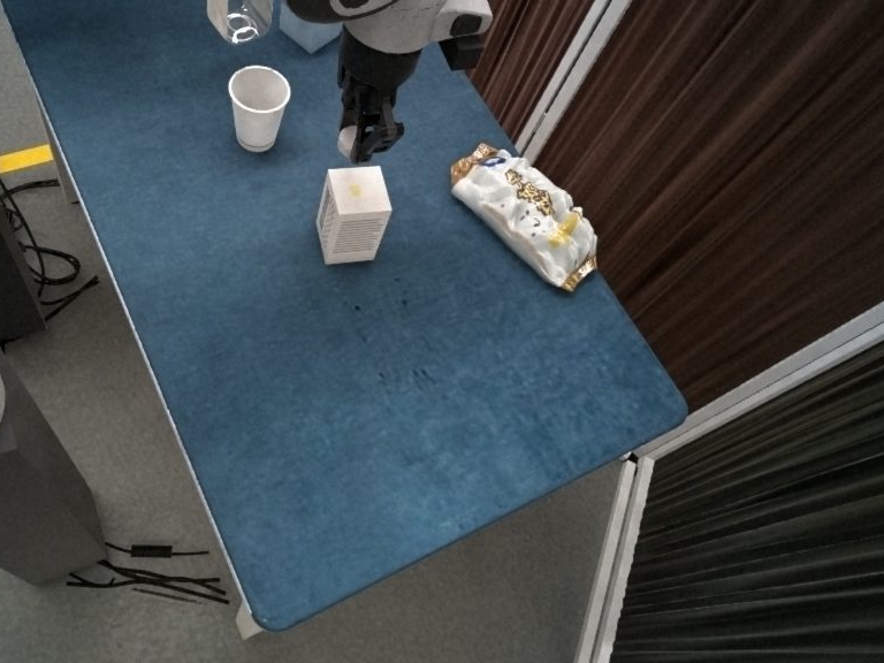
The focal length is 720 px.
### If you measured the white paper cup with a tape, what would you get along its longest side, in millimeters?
104

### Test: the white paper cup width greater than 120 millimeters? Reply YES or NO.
NO.

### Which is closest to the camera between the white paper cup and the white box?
white box

